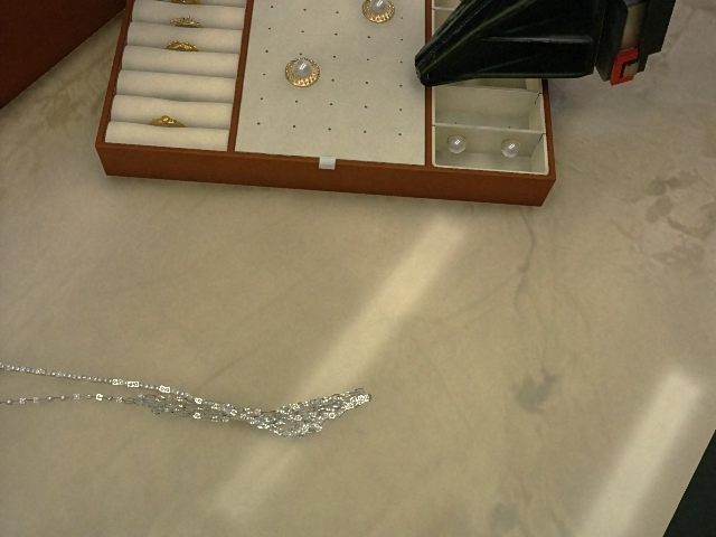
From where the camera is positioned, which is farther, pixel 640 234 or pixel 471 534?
pixel 640 234

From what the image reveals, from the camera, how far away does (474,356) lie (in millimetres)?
348

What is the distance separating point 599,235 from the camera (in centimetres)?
38.0

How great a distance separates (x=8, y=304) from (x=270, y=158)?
0.130 metres

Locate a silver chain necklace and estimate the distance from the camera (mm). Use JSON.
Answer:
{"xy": [299, 431], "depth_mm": 324}

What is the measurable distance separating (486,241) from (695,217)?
0.349 feet

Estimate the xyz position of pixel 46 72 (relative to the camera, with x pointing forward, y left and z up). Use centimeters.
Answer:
(39.7, 15.6, 9.8)

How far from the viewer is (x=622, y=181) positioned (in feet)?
1.293

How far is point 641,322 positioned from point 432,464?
0.119 meters

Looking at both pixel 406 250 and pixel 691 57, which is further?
pixel 691 57

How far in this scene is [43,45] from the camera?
384 mm

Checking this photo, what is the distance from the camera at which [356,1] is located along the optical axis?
1.315 feet

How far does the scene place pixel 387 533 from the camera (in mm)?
313

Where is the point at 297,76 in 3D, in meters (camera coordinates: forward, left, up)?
(0.374, 0.029, 0.091)

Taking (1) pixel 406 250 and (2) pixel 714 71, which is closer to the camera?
(1) pixel 406 250

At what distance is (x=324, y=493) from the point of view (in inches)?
12.51

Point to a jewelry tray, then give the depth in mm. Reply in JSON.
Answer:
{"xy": [188, 94], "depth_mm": 373}

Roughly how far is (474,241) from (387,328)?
6.2cm

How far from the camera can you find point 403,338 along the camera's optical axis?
0.349 m
